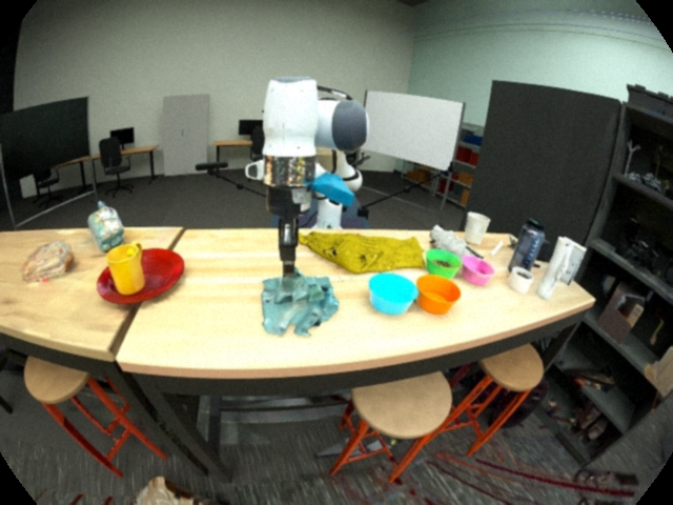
**How much further from the lens than the light blue cloth seen at (x=317, y=303) is the surface at (x=204, y=423), in cm? Round it. Just the number.**
47

**At what distance from the camera does the surface at (x=103, y=415) appear, in cm? Round it. Just the number.**
89

**How far away does the yellow mug seen at (x=129, y=270) sit from the point where this was shot, in cm? Round it. Just the number.**
50

**For the surface at (x=349, y=498) and the red plate seen at (x=155, y=270), whose distance to the camera is larger?**
surface at (x=349, y=498)

**depth of the stool seen at (x=410, y=417) relative to the surface at (x=256, y=336), how much more
Answer in cm. Round it. Just the number.**
16

